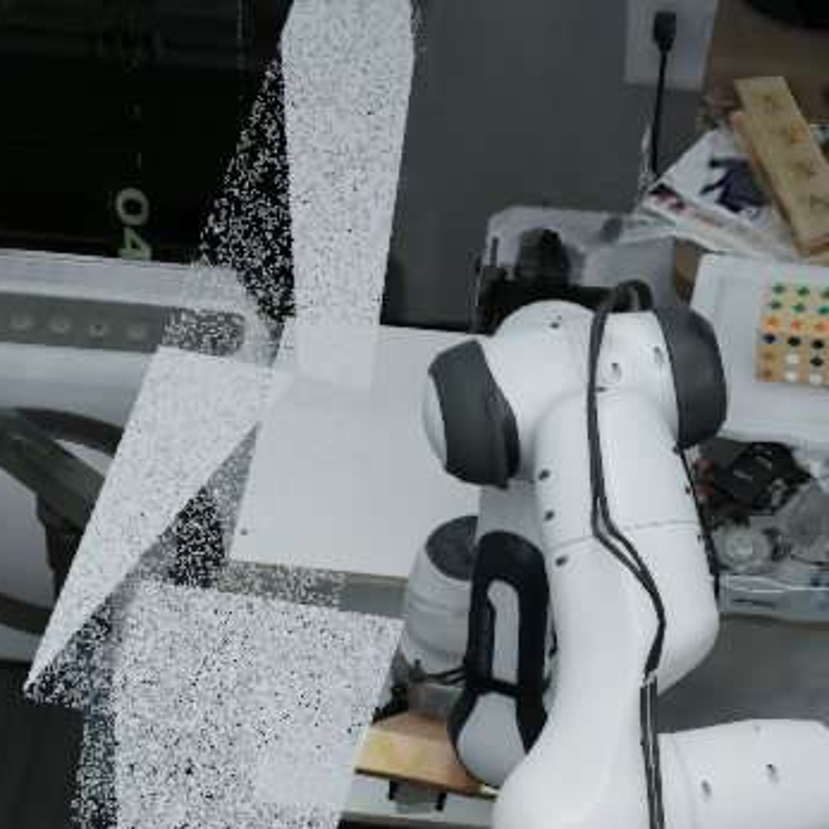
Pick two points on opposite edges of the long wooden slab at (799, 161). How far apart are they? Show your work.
Real size ≈ 6.4 cm
Edges: (759, 181), (821, 151)
Size in the image = √((821 - 759)² + (181 - 151)²) = 69 px
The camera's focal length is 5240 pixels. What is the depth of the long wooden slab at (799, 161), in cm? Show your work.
Distance = focal length × real size / size in the image = 5240 × 6.4 / 69 = 486.0 cm
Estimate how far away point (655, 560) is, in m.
3.587
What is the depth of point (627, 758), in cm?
356.6
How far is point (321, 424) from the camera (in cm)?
446.7
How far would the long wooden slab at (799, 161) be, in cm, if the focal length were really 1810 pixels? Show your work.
Distance = focal length × real size / size in the image = 1810 × 6.4 / 69 = 167.9 cm
